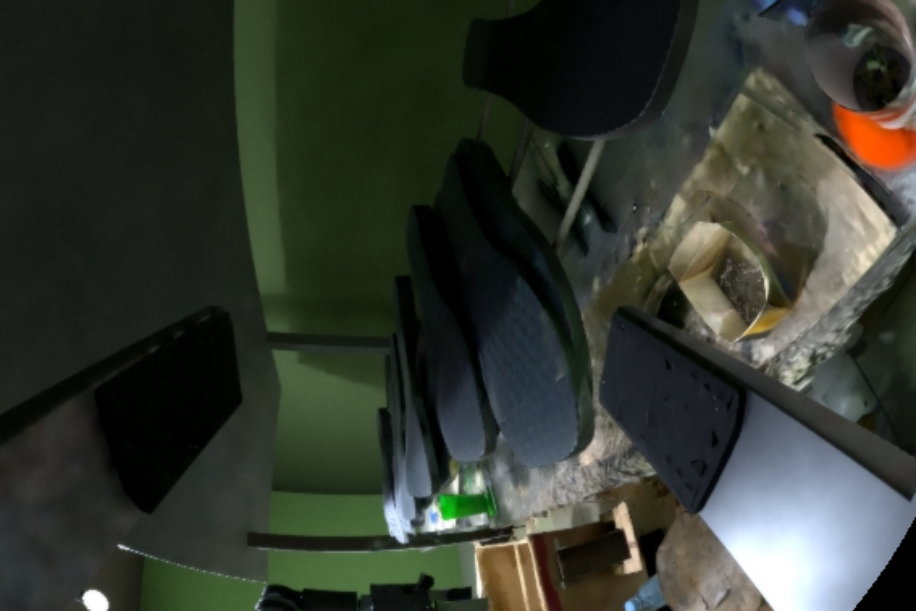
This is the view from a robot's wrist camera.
the sole seen at x=458, y=417 left-right offset relative to the gripper ... Right 2.6 centimeters
sideways alignment to the open container seen at x=687, y=262 ... Right 22.4 centimeters
claw tip to the spot at x=406, y=345 distance ... 32.0 centimeters
lateral gap from the jaws to the spot at x=517, y=324 ... Right 5.0 centimeters
